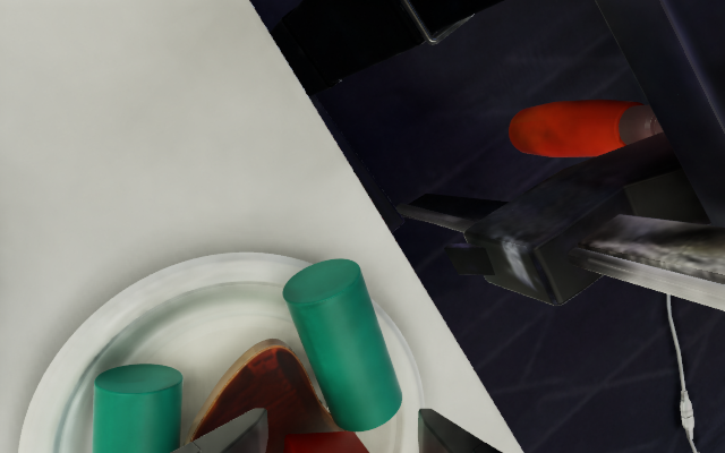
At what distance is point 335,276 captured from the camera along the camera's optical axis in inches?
8.33

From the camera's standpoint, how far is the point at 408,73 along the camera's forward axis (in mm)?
1042

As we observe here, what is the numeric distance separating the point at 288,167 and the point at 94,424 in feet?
0.38

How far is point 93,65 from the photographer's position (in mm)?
212

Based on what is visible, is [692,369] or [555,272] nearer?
[555,272]

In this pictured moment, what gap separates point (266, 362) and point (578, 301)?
3.608 ft

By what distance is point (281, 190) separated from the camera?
0.24 m

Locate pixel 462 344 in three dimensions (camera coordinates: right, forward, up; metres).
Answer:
(0.192, 1.140, -0.227)

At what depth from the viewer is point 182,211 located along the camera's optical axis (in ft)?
0.74

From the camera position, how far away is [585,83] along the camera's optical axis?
3.807 ft

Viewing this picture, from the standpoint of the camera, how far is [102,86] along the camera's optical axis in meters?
0.21

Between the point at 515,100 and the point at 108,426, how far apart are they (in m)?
1.04

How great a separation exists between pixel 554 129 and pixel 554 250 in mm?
115

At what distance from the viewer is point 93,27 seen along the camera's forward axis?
0.21 meters

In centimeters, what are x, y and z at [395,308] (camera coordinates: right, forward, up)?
(1.5, 26.0, -3.6)

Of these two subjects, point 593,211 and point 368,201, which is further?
point 368,201

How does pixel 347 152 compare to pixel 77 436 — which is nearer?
pixel 77 436
